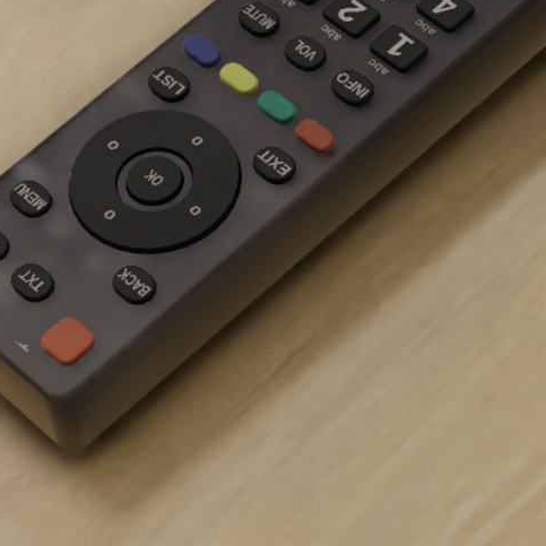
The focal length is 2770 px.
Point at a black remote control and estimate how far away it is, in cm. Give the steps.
Location: (224, 211)
Endpoints: (194, 15), (354, 211)
Size in the image = √((354 - 194)² + (211 - 15)²) = 253 px
Real size ≈ 4.8 cm
Depth = focal length × real size / size in the image = 2770 × 4.8 / 253 = 52.6 cm
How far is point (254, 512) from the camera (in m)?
0.487
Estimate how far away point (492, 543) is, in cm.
47.8
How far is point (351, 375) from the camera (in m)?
0.502
